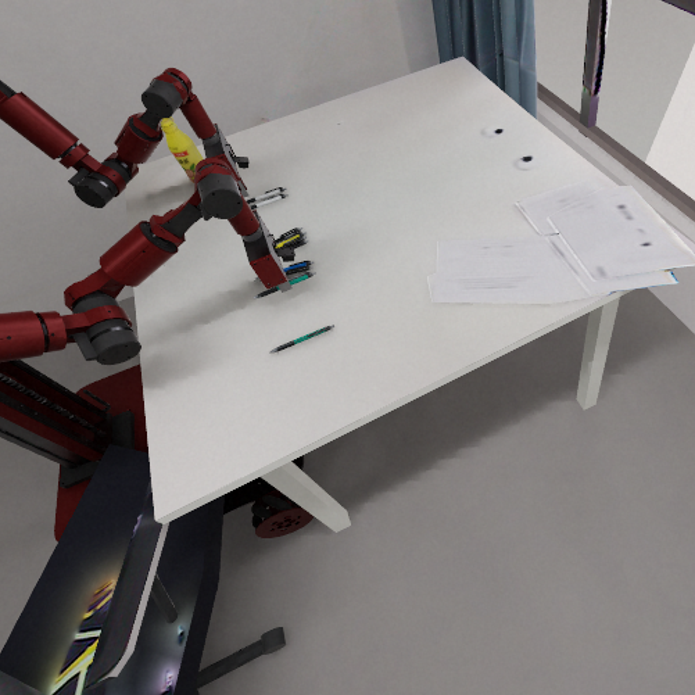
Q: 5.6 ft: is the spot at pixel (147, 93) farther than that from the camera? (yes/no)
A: no
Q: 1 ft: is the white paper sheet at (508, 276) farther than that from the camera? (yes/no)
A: yes
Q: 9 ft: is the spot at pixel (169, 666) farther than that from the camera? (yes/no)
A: no
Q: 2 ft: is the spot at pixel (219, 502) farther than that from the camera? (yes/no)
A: yes
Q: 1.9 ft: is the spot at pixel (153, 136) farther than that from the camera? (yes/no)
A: yes
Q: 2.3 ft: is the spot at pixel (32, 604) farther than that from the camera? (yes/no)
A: yes
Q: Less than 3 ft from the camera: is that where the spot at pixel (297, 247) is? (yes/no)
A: no
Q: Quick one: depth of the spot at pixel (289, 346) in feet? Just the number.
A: 3.6
